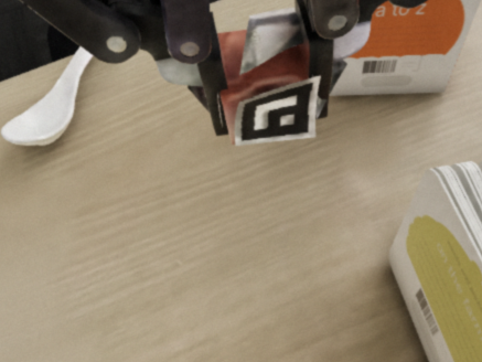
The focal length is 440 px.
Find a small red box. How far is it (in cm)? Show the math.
Location: (287, 100)
Endpoints: (254, 14), (282, 139)
Span in the image = √((282 - 254)² + (139 - 14)²) = 128 px
Physical span ≈ 4.1 cm
Distance from the camera = focal length × physical span / span in the image = 440 × 4.1 / 128 = 14.1 cm
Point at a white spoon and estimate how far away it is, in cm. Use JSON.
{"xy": [49, 113], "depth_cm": 34.6}
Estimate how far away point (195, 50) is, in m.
0.120
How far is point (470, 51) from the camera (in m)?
0.330
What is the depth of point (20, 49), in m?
1.556
